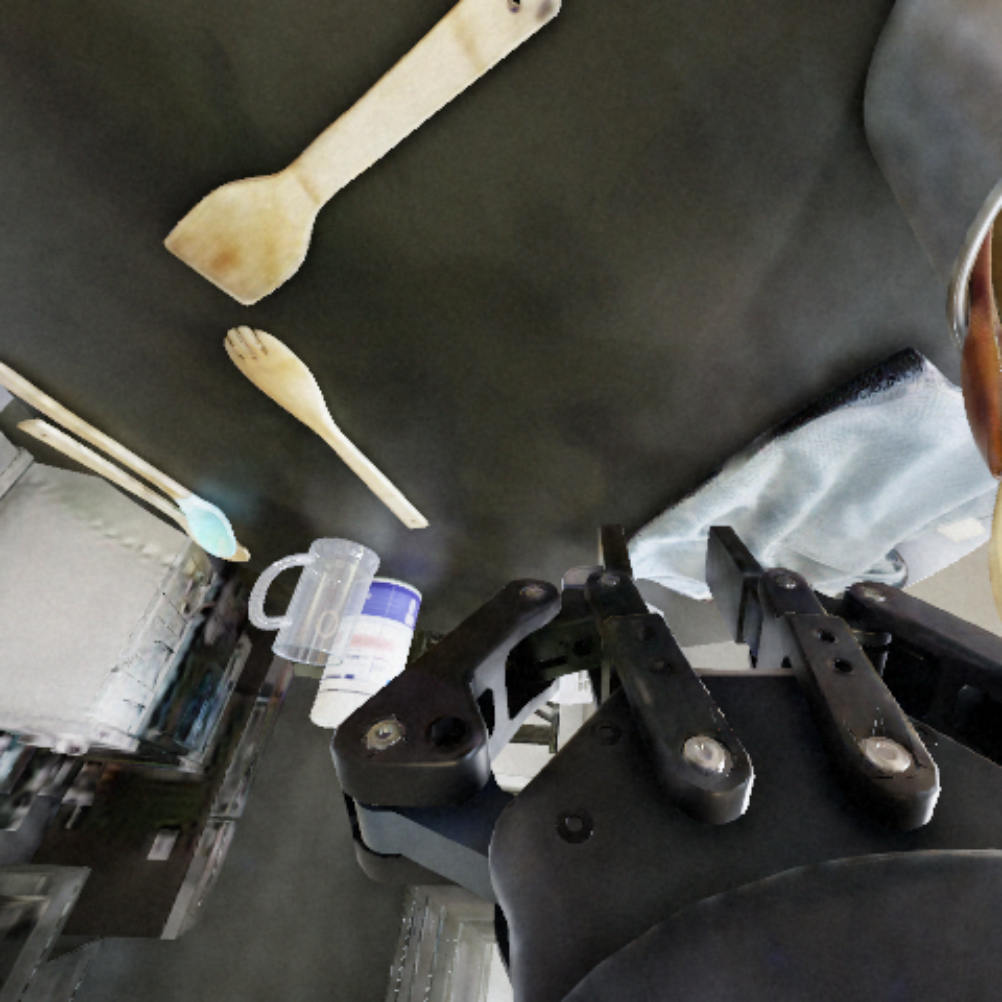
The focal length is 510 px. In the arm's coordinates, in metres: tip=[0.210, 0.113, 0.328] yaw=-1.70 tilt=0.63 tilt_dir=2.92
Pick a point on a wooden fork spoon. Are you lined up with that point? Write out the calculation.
Wooden fork spoon: at (272, 372)
Where the gripper would land if lowered straight down: (653, 201)
Offset right in the picture ≈ -0.308 m
Offset up in the picture ≈ -0.146 m
Picture right, in the arm's axes = (cos(yaw), sin(yaw)) = (cos(-1.70), sin(-1.70)) = (-0.129, -0.992)
Picture up, in the arm's axes = (-sin(yaw), cos(yaw)) = (0.992, -0.129)
Move = offset right * picture right + offset up * picture up = -0.308 * (-0.129, -0.992) + (-0.146) * (0.992, -0.129) = (-0.105, 0.324) m
Goal = tip + move = (0.210, 0.113) + (-0.105, 0.324) = (0.105, 0.437) m
Distance to move = sqrt((-0.105)^2 + 0.324^2) = 0.341 m
Lined up (within 0.02 m)? 0.341 >= 0.02, so no
